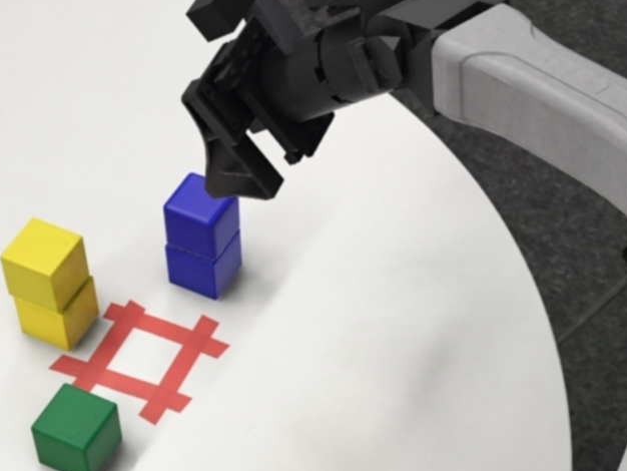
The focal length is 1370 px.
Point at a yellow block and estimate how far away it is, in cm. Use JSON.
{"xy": [51, 324], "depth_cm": 114.7}
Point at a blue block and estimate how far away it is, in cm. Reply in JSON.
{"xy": [204, 217], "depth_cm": 114.5}
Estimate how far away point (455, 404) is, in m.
1.153
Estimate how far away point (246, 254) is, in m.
1.253
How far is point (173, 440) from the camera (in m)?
1.115
